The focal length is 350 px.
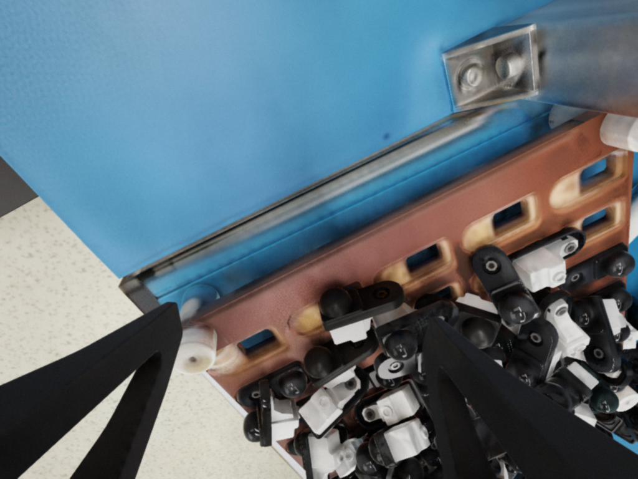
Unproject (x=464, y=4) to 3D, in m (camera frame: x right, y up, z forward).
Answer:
(0.083, 0.133, 0.197)

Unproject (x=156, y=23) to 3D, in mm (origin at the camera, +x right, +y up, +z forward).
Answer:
(-81, 108, 173)

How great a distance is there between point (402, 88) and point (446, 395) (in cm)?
17.8

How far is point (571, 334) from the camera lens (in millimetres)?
237

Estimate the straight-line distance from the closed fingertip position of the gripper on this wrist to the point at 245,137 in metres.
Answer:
0.136

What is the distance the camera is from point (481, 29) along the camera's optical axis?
20.5 centimetres

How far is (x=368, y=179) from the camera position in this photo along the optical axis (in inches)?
9.31

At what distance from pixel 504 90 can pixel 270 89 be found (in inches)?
5.53

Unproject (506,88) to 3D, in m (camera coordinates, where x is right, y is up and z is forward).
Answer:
(0.114, 0.091, 0.210)

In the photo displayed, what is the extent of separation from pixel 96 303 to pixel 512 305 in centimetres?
138.2

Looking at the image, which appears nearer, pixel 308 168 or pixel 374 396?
pixel 308 168

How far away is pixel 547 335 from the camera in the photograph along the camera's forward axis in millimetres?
219

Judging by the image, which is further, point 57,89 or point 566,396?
point 566,396

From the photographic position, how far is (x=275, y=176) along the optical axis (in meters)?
0.221

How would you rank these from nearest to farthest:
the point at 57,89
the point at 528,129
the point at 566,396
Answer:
the point at 57,89 → the point at 566,396 → the point at 528,129

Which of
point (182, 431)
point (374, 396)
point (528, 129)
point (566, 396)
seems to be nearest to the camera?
point (566, 396)

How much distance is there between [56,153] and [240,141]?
0.327 feet

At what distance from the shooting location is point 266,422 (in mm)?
229

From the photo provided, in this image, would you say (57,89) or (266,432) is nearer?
(57,89)

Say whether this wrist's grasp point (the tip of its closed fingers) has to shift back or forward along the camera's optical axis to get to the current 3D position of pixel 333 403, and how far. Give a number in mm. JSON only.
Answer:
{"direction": "forward", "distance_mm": 113}

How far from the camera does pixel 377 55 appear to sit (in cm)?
20.0

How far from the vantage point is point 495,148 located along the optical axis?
24.4cm

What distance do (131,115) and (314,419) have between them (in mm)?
211

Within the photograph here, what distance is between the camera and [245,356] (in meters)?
0.236

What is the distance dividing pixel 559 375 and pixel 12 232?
54.59 inches

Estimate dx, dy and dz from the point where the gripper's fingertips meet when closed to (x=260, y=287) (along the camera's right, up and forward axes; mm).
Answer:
(-30, -2, 98)

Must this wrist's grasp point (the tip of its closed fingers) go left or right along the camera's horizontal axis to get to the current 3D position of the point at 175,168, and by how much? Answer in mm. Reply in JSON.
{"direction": "left", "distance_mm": 81}
